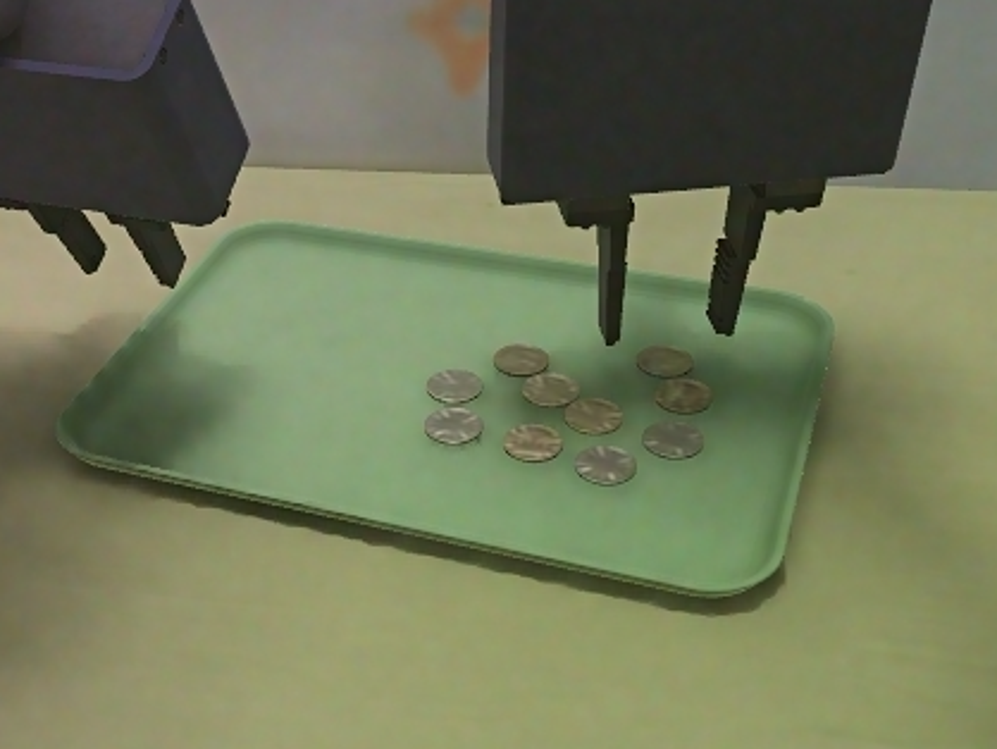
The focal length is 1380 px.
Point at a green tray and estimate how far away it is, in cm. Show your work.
Position in the image: (227, 382)
Edges: (147, 315), (805, 458)
Apparent span = sqrt((805 - 147)^2 + (458 - 315)^2) = 673 px
Actual span: about 29.7 cm
Depth = focal length * actual span / apparent span = 1380 * 29.7 / 673 = 60.9 cm
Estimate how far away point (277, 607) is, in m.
0.495
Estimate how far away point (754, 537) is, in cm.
50.3
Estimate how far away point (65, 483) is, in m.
0.559
